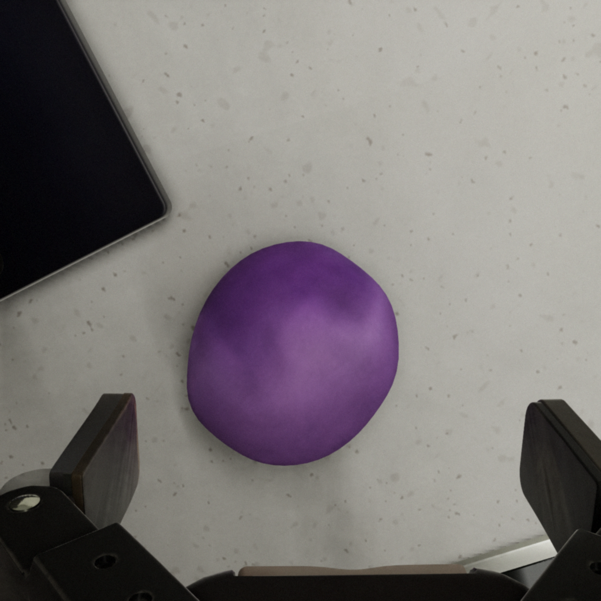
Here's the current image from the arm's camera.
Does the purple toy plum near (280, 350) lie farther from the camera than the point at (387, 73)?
no
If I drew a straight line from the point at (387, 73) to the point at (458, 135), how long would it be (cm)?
3.9
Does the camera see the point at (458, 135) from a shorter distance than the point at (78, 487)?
no
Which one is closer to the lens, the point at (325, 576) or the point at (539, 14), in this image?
point at (325, 576)
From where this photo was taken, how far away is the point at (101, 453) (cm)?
12.4
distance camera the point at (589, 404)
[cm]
29.8
